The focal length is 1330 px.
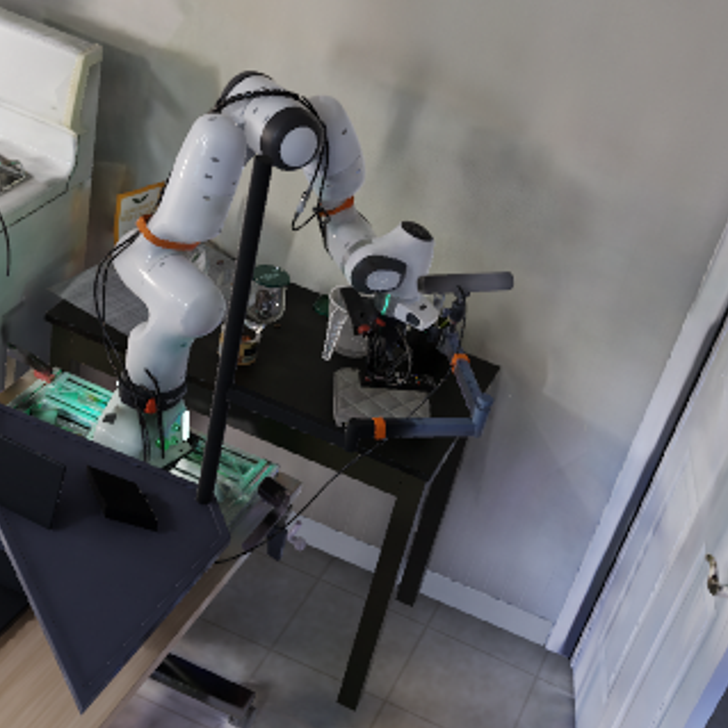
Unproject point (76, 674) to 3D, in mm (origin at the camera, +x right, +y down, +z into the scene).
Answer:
(-418, 449, 1883)

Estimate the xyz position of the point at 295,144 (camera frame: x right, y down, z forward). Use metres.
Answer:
(-0.112, -0.347, 2.233)

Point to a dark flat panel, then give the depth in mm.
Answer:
(115,596), 2036 mm

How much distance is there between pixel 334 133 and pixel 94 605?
0.899 m

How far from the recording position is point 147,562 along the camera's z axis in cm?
211.5

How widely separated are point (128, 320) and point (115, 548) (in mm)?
901

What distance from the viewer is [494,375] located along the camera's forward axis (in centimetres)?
307.2

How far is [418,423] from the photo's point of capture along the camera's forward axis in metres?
2.125

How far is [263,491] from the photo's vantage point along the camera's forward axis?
2474 mm

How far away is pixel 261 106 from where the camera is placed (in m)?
2.260

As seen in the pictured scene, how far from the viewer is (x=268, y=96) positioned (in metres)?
2.268

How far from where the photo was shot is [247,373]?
9.401 ft

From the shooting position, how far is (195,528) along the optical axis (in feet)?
7.249
